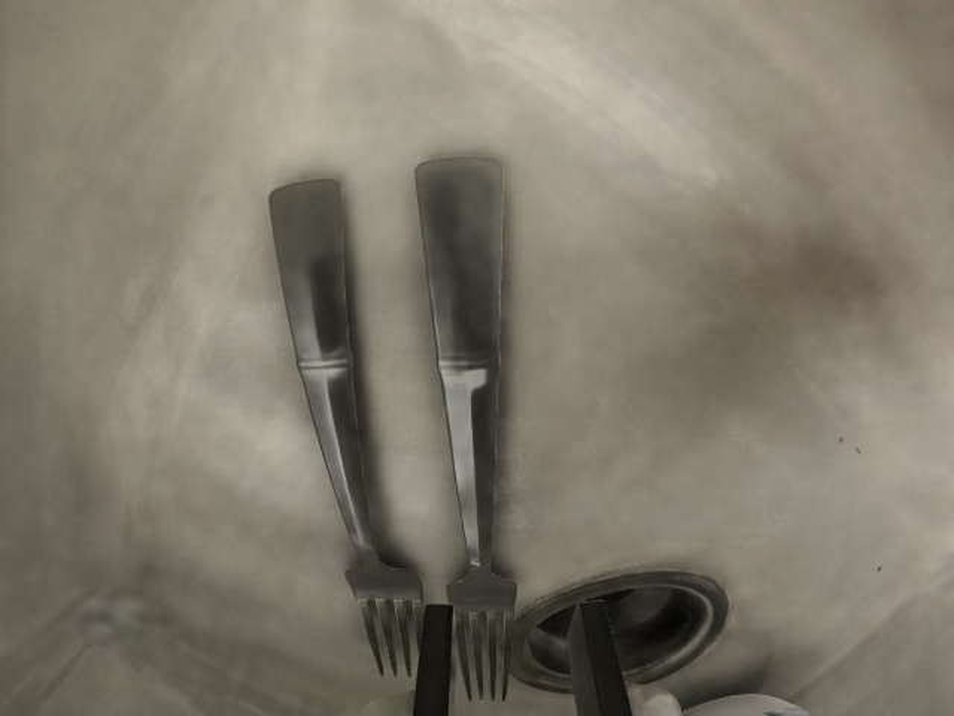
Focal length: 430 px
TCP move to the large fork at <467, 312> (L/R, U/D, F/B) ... 12 mm left; 71 mm up; 37 mm forward.
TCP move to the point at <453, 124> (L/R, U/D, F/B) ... 15 mm left; 117 mm up; 44 mm forward.
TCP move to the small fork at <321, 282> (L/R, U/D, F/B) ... 49 mm left; 79 mm up; 38 mm forward.
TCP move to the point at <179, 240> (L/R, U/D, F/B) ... 93 mm left; 94 mm up; 38 mm forward.
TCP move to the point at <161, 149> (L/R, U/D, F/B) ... 90 mm left; 120 mm up; 31 mm forward.
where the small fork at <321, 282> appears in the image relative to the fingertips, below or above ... Above.
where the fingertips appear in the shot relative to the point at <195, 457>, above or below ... Below.
